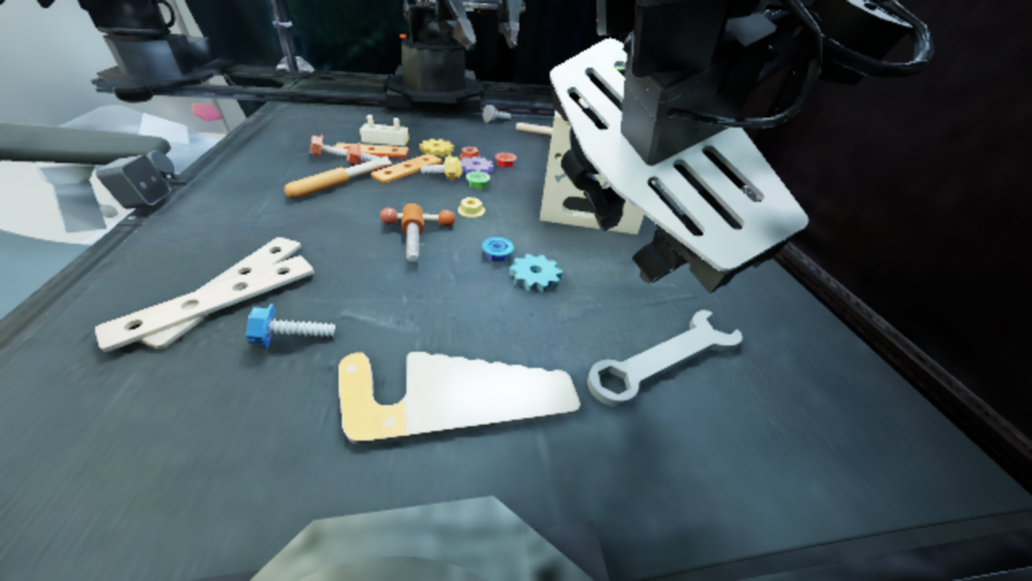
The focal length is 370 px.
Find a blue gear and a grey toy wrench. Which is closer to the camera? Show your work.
Blue gear: at (520, 270), depth ≈ 38.4 cm
Grey toy wrench: at (690, 339), depth ≈ 33.1 cm
Depths: 33.1 < 38.4
Answer: grey toy wrench
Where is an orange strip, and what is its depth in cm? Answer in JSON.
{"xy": [421, 160], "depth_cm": 57.4}
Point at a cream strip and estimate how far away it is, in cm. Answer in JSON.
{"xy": [110, 336], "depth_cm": 27.6}
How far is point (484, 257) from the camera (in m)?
0.41
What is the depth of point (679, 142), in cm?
17.0
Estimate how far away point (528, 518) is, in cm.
22.1
